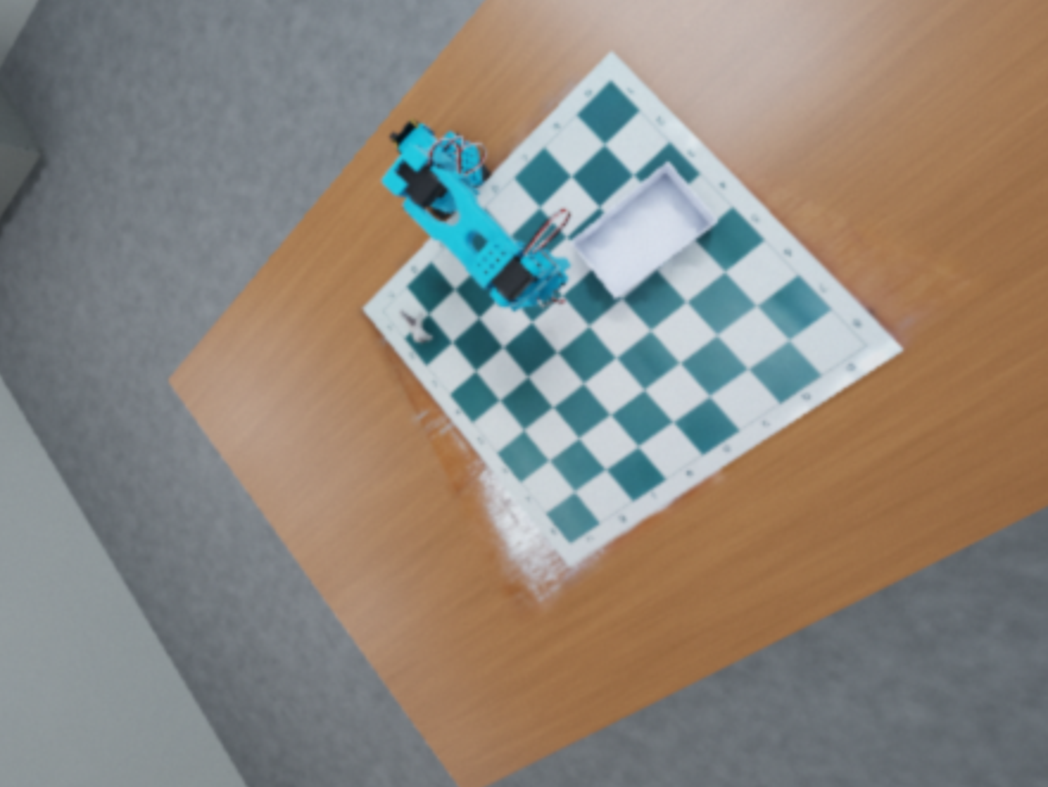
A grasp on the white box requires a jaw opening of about 99 millimeters.
